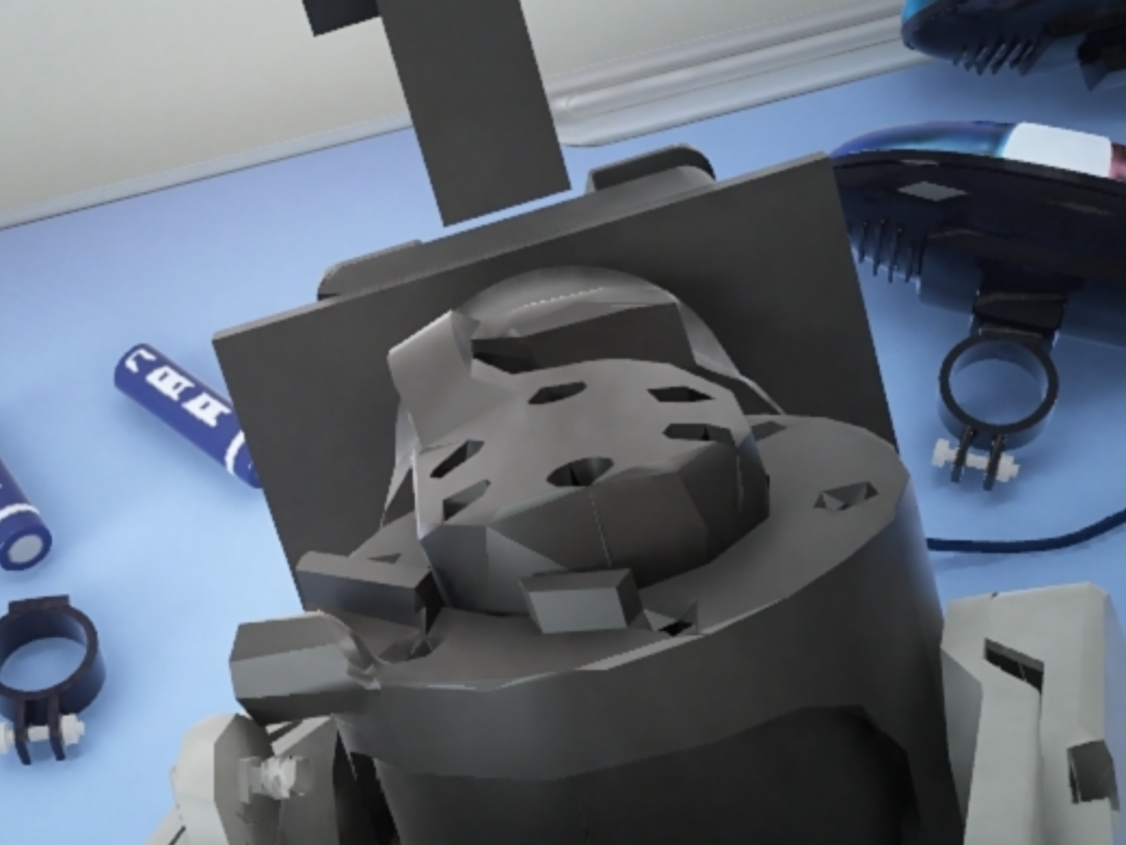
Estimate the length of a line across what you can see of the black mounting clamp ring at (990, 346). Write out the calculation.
Real size ≈ 3.5 cm
Opposite edges: (979, 468), (1011, 326)
Size in the image = √((1011 − 979)² + (468 − 326)²) = 146 px
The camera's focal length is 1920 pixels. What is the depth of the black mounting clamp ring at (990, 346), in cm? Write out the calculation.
Depth = focal length × real size ÷ size in the image = 1920 × 3.5 ÷ 146 = 46.0 cm
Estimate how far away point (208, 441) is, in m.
0.449
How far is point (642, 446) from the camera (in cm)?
17.8
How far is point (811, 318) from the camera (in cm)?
30.7
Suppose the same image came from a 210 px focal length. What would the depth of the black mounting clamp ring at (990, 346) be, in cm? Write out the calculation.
Depth = focal length × real size ÷ size in the image = 210 × 3.5 ÷ 146 = 5.0 cm
